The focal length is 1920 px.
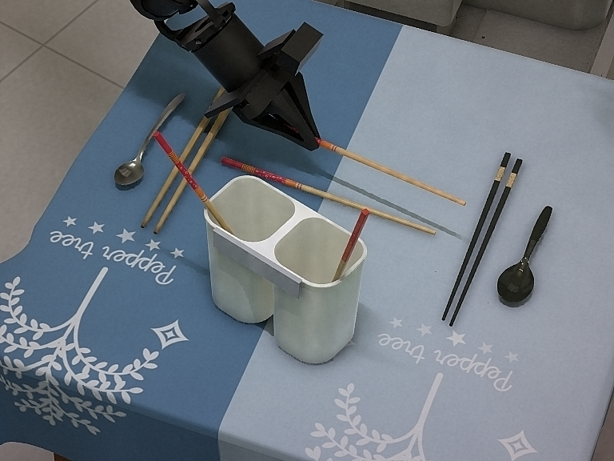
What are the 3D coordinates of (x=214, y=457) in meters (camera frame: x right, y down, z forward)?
(-0.085, 0.210, 1.774)

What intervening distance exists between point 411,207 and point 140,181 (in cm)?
27.5

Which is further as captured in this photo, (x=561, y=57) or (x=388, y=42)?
(x=561, y=57)

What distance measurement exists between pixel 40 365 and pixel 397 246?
372mm

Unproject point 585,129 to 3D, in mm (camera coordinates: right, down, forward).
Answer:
(292, -106, 2013)

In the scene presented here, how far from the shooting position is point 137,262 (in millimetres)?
1865

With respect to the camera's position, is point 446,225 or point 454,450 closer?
point 454,450

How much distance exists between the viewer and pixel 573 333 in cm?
182.6

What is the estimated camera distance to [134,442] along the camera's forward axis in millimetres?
1801

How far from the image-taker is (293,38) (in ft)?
5.915

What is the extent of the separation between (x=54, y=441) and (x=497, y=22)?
36.90 inches

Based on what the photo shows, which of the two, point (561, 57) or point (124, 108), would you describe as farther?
point (561, 57)

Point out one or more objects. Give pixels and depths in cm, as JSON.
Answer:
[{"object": "plain wooden chopstick", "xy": [203, 125], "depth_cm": 198.6}, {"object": "black chopstick", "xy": [512, 179], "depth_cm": 195.0}, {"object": "black spoon", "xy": [508, 290], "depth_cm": 185.6}, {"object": "red ended chopstick", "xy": [392, 173], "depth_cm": 186.9}, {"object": "silver spoon", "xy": [133, 174], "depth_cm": 194.1}]

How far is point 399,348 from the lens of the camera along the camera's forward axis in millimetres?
1805

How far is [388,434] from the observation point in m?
1.737

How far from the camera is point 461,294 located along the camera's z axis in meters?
1.847

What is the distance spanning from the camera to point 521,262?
1.870 m

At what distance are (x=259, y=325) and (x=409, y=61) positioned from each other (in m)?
0.405
